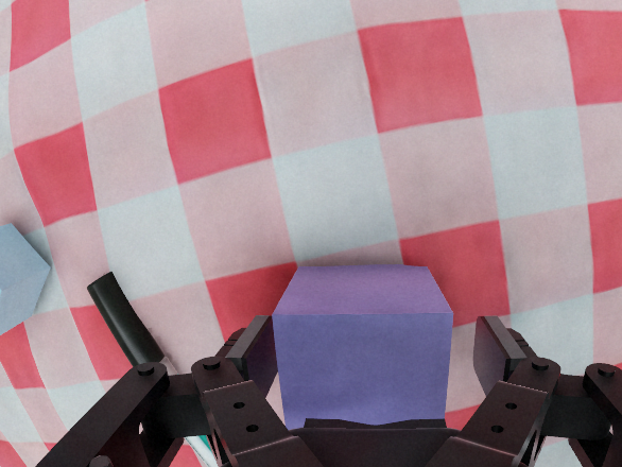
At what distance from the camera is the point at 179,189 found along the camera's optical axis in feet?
0.535

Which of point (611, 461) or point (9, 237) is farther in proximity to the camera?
point (9, 237)

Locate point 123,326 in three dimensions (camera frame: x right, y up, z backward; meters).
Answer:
(-0.081, -0.037, -0.162)

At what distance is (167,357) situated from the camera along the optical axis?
0.176m

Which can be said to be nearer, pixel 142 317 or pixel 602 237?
pixel 602 237

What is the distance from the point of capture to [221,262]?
0.547 feet

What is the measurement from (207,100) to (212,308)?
0.085m

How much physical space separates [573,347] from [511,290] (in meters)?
0.046

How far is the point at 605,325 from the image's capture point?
0.492ft

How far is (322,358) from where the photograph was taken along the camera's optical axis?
0.377 feet

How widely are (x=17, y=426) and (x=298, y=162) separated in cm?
25.0

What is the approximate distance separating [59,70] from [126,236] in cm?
8.6

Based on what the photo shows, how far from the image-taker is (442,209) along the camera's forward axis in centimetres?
15.2

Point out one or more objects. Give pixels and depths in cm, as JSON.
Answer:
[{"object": "black marker cap", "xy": [140, 343], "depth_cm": 16.4}]

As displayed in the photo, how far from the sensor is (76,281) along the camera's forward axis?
0.175 metres

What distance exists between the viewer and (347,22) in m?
0.142

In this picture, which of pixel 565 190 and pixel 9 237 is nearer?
pixel 565 190

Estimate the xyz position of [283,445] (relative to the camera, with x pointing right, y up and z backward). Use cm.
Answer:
(-0.6, -3.5, -6.4)
